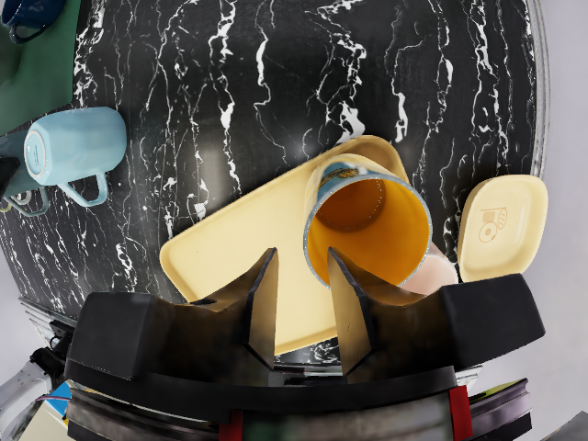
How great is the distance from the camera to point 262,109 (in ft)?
0.779

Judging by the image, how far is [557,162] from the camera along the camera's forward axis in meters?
0.248

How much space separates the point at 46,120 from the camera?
148 mm

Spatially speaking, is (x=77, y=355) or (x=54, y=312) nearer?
(x=77, y=355)

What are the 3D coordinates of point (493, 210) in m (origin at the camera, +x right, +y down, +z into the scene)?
(0.251, -0.012, 0.253)

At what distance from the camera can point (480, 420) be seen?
0.073ft

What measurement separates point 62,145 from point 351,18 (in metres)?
0.304

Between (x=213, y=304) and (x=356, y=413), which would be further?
(x=213, y=304)

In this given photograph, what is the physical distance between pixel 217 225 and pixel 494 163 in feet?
1.117

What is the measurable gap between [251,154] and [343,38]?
0.505 ft

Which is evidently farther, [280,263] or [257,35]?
[280,263]

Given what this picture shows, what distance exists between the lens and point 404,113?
9.01 inches

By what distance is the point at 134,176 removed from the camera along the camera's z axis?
0.270 meters

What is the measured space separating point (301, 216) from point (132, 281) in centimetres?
27.9

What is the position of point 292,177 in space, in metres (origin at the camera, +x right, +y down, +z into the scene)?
(-0.001, -0.043, 0.257)

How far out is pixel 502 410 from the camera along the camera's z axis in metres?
0.022

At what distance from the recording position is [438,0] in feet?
0.571
